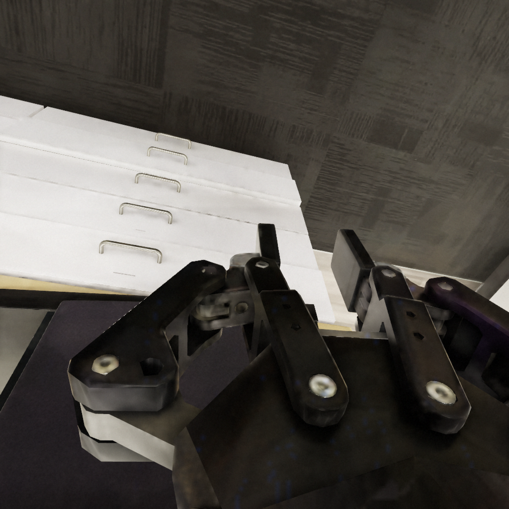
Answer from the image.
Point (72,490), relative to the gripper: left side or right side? left
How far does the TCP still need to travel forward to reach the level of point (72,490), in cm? 2.3
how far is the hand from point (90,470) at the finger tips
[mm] 298
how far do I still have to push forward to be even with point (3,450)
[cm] 5.3
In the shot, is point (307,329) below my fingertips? yes
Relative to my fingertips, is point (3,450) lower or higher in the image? lower
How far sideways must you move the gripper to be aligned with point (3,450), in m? 0.250 to the left
